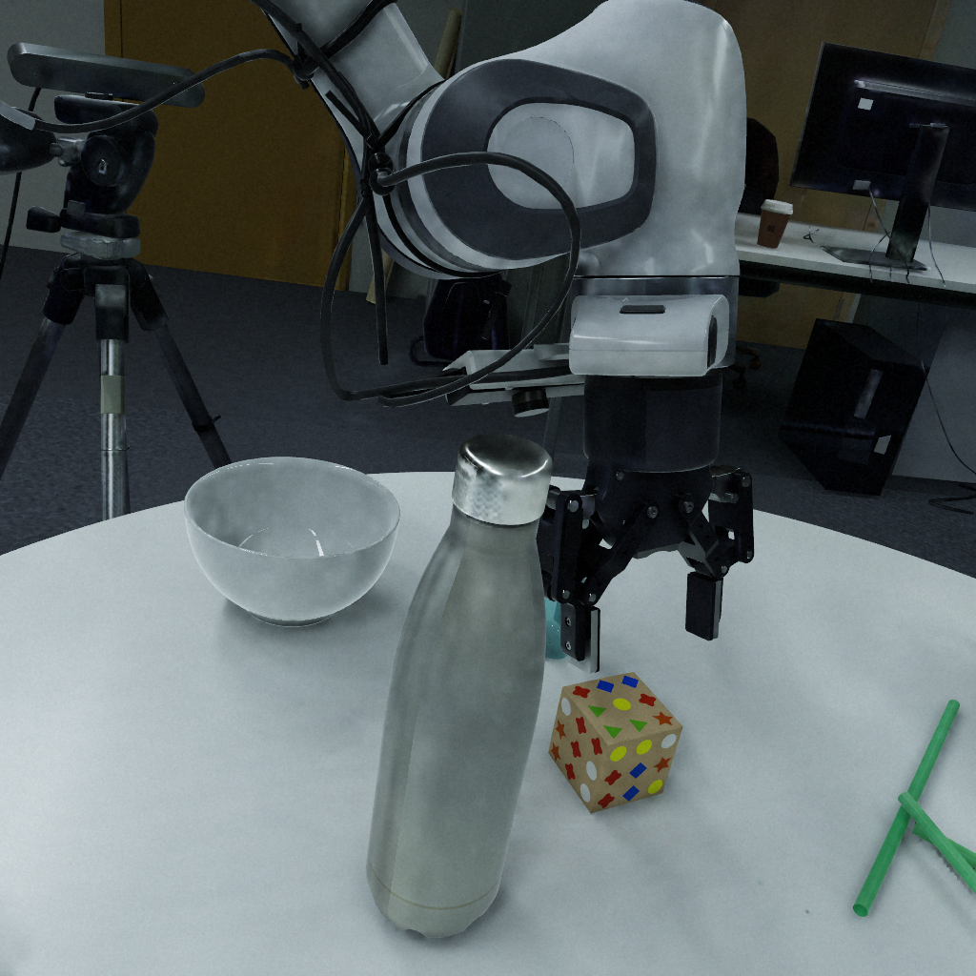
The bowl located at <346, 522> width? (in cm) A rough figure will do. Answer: 14 cm.
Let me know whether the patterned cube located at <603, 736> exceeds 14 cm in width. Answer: Nope.
